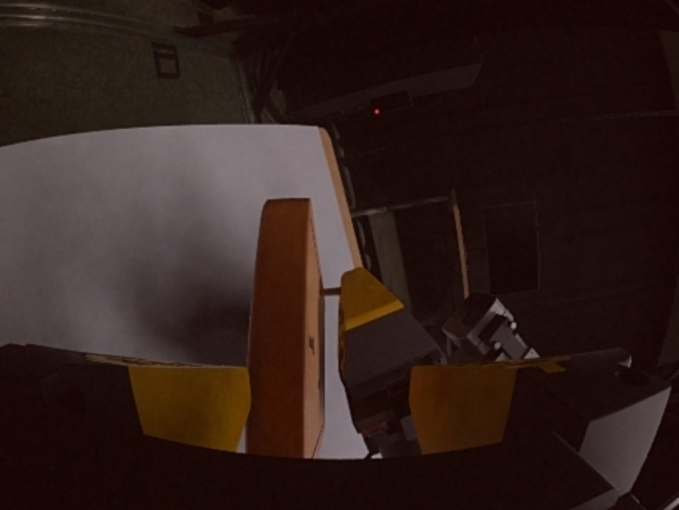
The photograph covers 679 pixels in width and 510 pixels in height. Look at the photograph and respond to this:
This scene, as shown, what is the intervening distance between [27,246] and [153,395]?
0.414 ft

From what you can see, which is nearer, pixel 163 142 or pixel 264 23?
pixel 163 142

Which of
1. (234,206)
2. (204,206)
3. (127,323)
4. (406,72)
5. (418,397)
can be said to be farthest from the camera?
(406,72)

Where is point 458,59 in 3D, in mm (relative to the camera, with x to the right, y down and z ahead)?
(530, -873, 1145)

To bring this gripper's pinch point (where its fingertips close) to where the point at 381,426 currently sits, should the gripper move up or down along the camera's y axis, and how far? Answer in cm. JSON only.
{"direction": "down", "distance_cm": 5.2}

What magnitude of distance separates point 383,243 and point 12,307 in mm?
1820

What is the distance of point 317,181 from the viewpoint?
395 millimetres

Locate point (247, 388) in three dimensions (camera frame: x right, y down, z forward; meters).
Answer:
(-0.030, 0.044, 0.094)

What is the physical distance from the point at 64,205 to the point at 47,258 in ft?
0.094

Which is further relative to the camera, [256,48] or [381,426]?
[256,48]

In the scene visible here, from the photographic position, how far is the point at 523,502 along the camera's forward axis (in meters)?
0.012

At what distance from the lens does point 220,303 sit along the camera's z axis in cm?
21.8

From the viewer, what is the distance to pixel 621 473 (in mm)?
24

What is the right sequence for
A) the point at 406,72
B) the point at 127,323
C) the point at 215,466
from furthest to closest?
the point at 406,72 → the point at 127,323 → the point at 215,466

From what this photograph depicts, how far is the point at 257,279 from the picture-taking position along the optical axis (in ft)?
0.375

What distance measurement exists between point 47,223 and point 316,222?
0.972 ft

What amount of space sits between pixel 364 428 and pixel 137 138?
0.220m

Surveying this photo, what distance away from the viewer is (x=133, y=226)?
0.512 ft

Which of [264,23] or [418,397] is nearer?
[418,397]

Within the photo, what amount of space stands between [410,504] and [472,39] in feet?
5.147

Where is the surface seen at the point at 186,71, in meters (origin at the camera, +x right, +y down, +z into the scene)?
(-0.541, -0.649, 0.887)

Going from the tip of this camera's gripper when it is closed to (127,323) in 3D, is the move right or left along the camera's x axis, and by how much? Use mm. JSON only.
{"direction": "left", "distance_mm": 115}

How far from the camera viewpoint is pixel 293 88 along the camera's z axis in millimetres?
1423

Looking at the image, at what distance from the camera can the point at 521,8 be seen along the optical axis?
77.7cm

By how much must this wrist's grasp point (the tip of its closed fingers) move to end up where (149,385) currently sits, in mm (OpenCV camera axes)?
(-30, -22, -53)

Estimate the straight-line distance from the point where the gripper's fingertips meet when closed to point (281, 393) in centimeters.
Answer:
1.7

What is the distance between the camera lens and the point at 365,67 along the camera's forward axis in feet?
4.221
